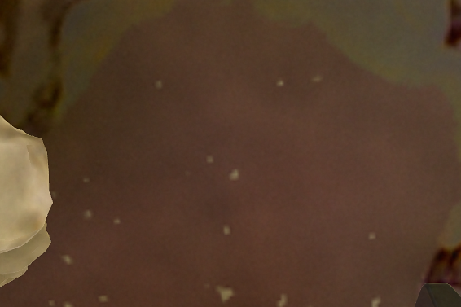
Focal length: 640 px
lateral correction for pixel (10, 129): left
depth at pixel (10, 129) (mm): 140
